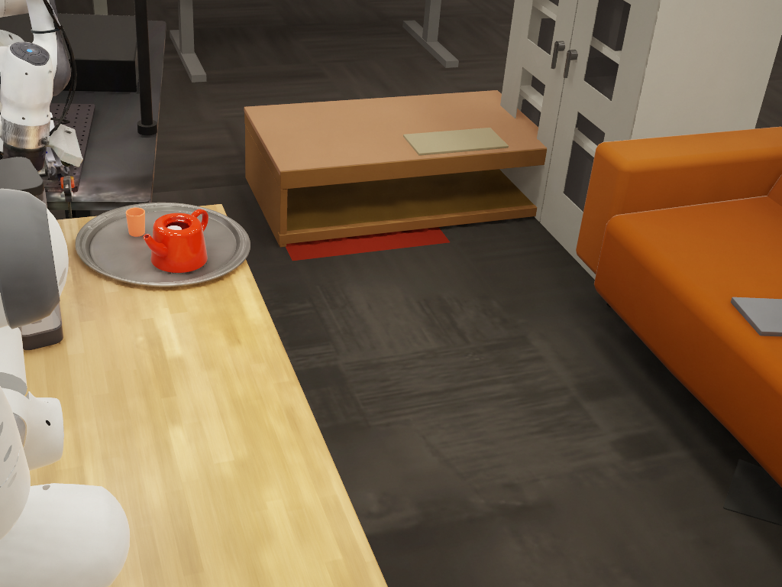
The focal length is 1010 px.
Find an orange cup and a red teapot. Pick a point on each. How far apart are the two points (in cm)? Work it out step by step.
Orange cup: pixel (133, 225), depth: about 205.7 cm
Red teapot: pixel (181, 245), depth: about 194.0 cm
Gap across the image: about 13.2 cm
Depth gap = 205.7 - 194.0 = 11.7 cm
Distance = sqrt(gap across the image^2 + depth gap^2) = sqrt(13.2^2 + 11.7^2) = 17.6 cm
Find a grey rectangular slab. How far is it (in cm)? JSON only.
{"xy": [762, 312], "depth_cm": 254.3}
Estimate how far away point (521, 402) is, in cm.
289.8
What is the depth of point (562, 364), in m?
3.07
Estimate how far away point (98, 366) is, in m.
1.71
